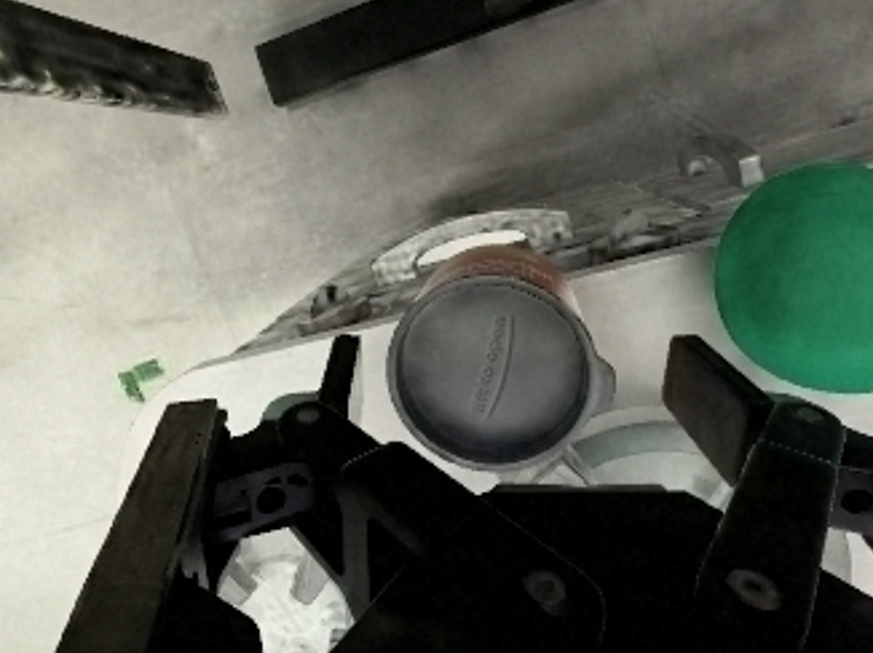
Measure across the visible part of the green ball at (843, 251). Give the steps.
Actual span ≈ 6.9 cm
Endpoints: (843, 160), (843, 395)
Span in the image = 395 − 160 = 235 px
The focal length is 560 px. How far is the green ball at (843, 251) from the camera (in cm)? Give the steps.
Distance = focal length × actual span / span in the image = 560 × 6.9 / 235 = 16.4 cm
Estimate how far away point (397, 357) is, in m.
0.178
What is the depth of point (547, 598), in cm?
6.7
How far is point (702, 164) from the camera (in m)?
0.400
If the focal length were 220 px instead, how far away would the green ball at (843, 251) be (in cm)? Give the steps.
Distance = focal length × actual span / span in the image = 220 × 6.9 / 235 = 6.5 cm
